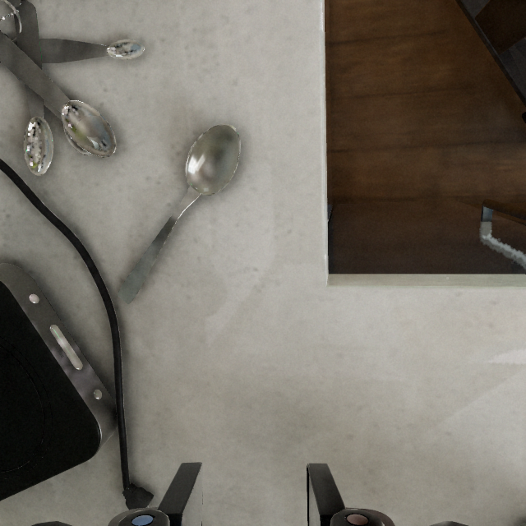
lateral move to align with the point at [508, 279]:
17.7 centimetres to the right.
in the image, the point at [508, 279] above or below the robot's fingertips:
Above.
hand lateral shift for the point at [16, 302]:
18.2 centimetres to the left.
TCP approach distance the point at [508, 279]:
15.1 centimetres.
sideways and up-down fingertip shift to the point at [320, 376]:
4.7 centimetres to the right; 0.9 centimetres up.
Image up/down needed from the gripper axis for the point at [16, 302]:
Up.
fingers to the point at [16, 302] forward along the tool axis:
16.9 centimetres.
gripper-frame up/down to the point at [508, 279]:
8.1 centimetres up.
